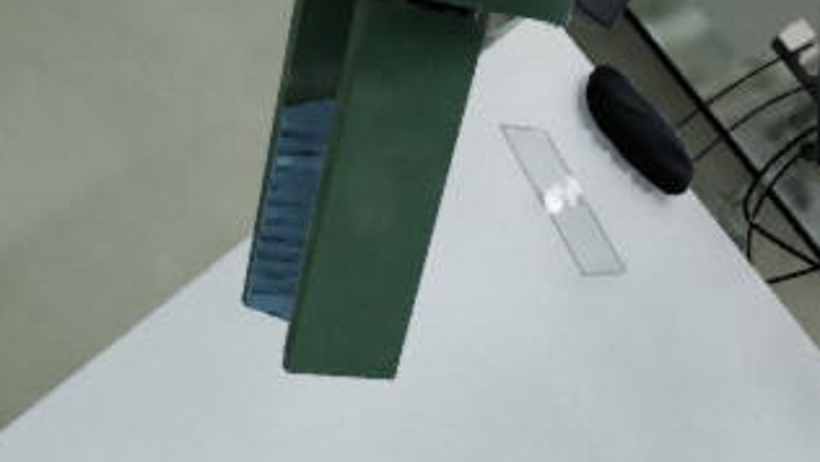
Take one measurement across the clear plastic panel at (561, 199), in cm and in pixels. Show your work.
True size ~ 10.8 cm
Edge pixels: (516, 124), (606, 274)
Size in the image = sqrt((606 - 516)**2 + (274 - 124)**2) = 175 px
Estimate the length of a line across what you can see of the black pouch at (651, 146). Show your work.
True size ~ 10.0 cm
Edge pixels: (589, 77), (687, 186)
Size in the image = sqrt((687 - 589)**2 + (186 - 77)**2) = 147 px
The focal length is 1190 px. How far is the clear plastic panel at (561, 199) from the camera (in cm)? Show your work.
Depth = focal length * true size / size in the image = 1190 * 10.8 / 175 = 73.4 cm
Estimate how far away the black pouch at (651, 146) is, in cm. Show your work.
Depth = focal length * true size / size in the image = 1190 * 10.0 / 147 = 81.0 cm
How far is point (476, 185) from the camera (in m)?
0.67
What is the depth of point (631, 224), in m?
0.77
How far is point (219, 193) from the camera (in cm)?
169.7
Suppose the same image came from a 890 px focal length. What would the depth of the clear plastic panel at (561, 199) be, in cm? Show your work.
Depth = focal length * true size / size in the image = 890 * 10.8 / 175 = 54.9 cm
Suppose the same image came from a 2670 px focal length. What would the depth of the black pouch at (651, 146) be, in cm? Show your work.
Depth = focal length * true size / size in the image = 2670 * 10.0 / 147 = 181.6 cm
